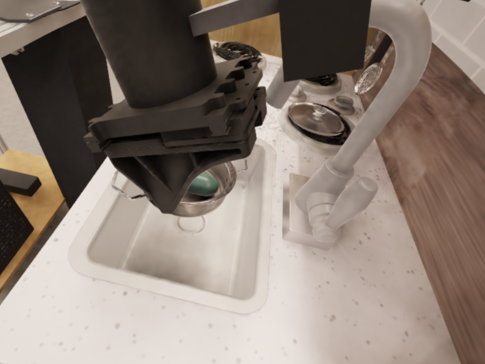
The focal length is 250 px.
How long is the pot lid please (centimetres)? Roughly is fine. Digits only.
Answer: 9
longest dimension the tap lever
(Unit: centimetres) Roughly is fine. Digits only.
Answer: 5
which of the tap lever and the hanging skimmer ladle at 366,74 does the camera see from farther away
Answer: hanging skimmer ladle
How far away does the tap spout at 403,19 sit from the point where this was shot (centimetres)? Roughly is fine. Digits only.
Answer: 15
